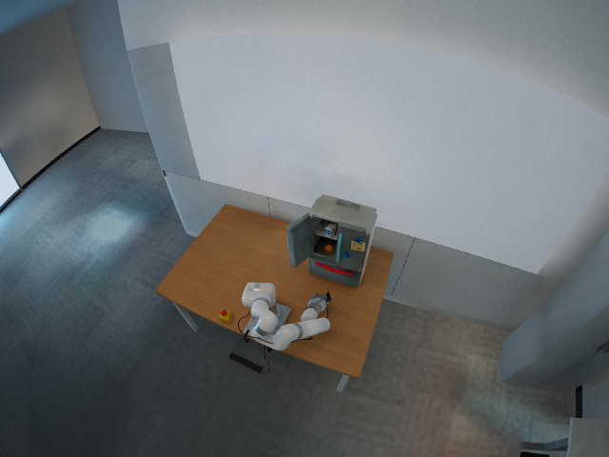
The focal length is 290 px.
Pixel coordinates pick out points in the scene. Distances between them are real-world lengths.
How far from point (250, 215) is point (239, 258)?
48.1cm

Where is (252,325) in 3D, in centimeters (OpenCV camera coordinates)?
(-33.6, 62.6, 177.0)

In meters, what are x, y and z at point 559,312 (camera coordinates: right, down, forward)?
(1.882, 0.620, 1.459)

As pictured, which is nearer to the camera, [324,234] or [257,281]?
[324,234]

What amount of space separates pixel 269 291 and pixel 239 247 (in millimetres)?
765

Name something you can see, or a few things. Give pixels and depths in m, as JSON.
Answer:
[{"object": "toy fridge", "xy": [309, 235], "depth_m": 1.738}]

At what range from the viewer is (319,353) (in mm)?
1636

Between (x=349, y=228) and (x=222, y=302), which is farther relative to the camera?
(x=222, y=302)

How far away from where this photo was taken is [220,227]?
7.891 feet

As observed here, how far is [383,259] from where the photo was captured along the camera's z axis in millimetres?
2139

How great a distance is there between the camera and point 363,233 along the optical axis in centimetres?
156.5

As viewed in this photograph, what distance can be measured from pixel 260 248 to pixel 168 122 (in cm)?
135.9

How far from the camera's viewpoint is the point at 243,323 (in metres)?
1.783

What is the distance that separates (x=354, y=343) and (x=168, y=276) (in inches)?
57.04

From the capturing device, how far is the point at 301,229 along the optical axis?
64.21 inches

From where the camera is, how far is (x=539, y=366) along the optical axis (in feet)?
5.174

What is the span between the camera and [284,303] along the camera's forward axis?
6.206 feet

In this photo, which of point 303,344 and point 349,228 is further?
point 303,344
